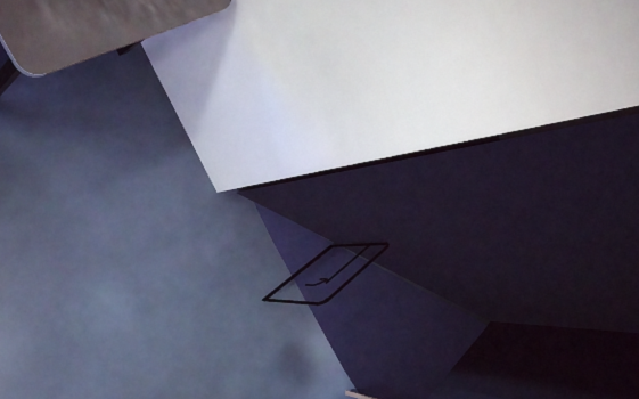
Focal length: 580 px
Please tell me the depth of point 267,57 as seen from the camera. Use metres. Return JSON.
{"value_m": 2.08}

is point 22,57 behind point 82,80 depth-wise
Return JSON.
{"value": false}

I want to know how far point 234,32 is from point 62,371. Use metres. Return JSON.
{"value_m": 1.46}

What's the distance between point 320,149 and point 82,80? Use metres. Return JSON.
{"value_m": 1.07}

What's the camera's distance to point 62,371? Use metres. Return JSON.
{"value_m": 2.25}

Guess how far point 64,342 is from the lens. Use metres. Return JSON.
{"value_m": 2.26}

Tell me how far it is between point 64,342 and point 267,57. Use metres. Return JSON.
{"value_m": 1.36}

Tell me the distance from the camera to point 320,149. Use metres. Return JSON.
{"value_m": 2.12}

